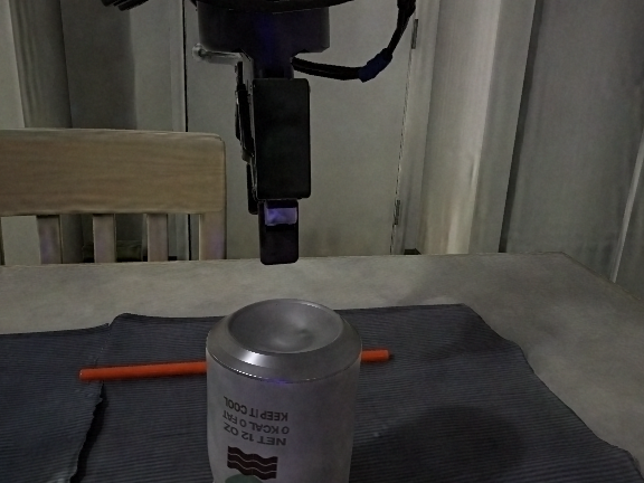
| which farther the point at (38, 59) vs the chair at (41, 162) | The point at (38, 59) |
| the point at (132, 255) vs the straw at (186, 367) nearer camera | The straw at (186, 367) |
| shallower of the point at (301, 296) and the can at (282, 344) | The can at (282, 344) |
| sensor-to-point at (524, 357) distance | 458 millimetres |
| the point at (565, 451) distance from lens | 353 millimetres |
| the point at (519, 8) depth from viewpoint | 1818 millimetres |
